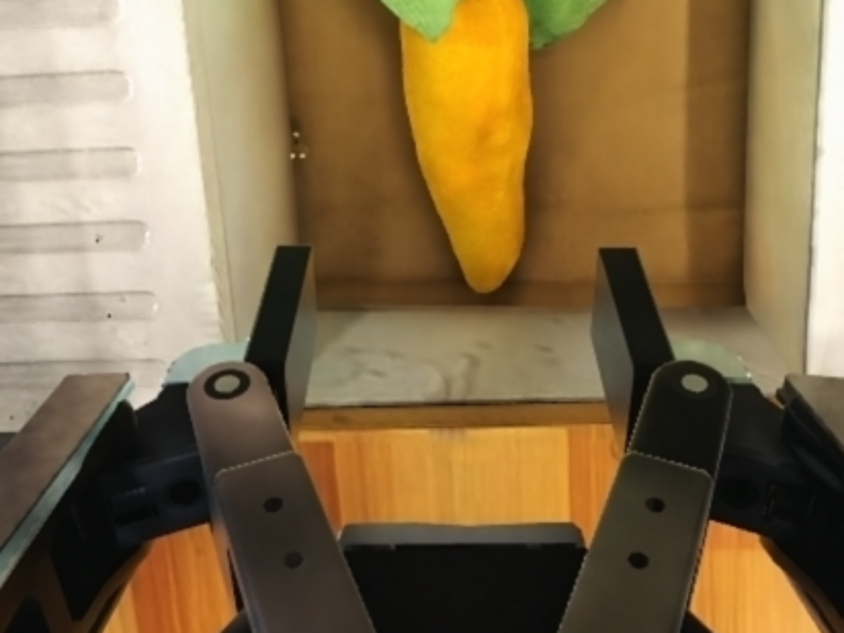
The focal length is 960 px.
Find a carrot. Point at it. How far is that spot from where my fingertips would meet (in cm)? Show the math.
Where the fingertips would meet: pixel (453, 283), depth ~ 19.2 cm
Carrot: pixel (476, 56), depth ~ 25.7 cm
Forward = object depth - fingertip depth = 25.7 - 19.2 = 6.5 cm
Right of the fingertips ~ 0.7 cm
Down from the fingertips ~ -5.6 cm
Total distance = sqrt(forward**2 + right**2 + down**2) = sqrt(6.5**2 + 0.7**2 + (-5.6)**2) = 8.6 cm
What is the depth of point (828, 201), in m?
0.234
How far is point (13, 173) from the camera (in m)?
0.234
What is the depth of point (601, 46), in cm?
29.7
